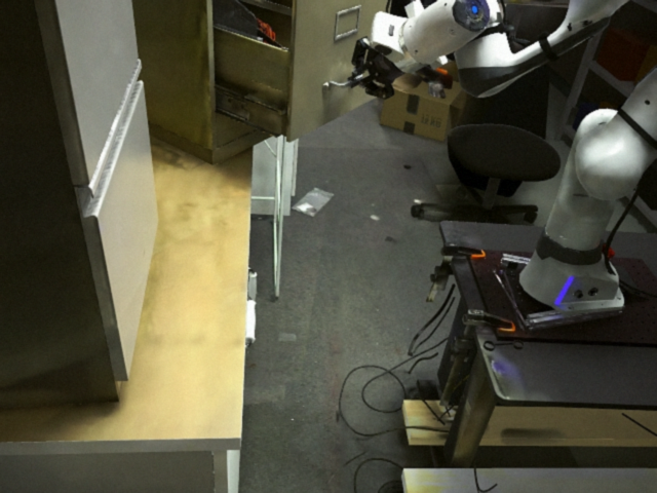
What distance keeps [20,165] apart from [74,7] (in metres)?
0.160

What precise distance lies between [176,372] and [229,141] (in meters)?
0.660

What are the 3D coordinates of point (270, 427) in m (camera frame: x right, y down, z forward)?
(-0.184, 0.574, 1.819)

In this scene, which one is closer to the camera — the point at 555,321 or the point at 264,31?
the point at 555,321

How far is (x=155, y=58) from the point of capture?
1276mm

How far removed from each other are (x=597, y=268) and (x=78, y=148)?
1.039 m

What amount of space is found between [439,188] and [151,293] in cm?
236.3

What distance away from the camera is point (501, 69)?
39.59 inches

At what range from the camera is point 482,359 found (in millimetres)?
1148

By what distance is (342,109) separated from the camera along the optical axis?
129.8 cm

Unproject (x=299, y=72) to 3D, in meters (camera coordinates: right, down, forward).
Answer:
(-0.056, -0.335, 1.105)

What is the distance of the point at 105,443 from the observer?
747 millimetres

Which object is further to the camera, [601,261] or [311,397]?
[311,397]

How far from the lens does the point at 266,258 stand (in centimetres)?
250.1

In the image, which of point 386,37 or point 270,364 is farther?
point 270,364

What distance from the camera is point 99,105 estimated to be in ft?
2.057

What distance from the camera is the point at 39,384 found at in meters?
0.750
